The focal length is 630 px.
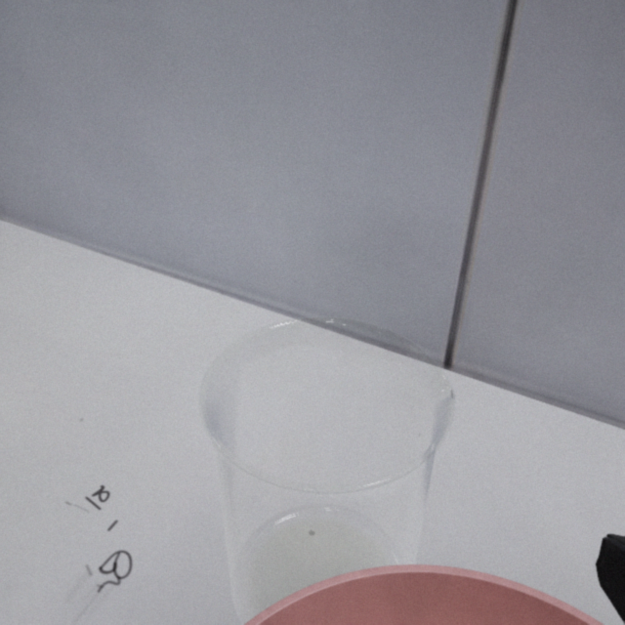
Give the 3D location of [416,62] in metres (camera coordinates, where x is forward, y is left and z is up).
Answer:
(0.291, -0.048, 0.116)

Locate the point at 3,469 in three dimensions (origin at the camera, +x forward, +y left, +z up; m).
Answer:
(0.306, 0.150, -0.076)

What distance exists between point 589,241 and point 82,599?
0.270 m

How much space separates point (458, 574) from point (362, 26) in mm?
239

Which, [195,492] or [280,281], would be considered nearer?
[195,492]

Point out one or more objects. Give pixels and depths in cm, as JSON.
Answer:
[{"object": "clear beaker", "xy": [347, 404], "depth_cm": 24.7}]

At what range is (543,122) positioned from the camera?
27.8cm

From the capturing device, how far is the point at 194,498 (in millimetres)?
293

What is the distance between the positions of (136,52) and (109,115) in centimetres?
5.2

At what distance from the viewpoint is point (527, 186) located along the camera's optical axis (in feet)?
0.972

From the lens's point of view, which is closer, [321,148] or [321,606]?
[321,606]

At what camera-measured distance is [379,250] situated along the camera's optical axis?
356mm

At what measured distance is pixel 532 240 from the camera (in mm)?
309

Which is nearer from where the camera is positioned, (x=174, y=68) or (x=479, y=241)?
(x=479, y=241)

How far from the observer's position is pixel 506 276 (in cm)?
32.6

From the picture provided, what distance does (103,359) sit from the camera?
374mm

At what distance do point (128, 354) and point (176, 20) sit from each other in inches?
7.51

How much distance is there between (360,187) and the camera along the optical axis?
0.340m
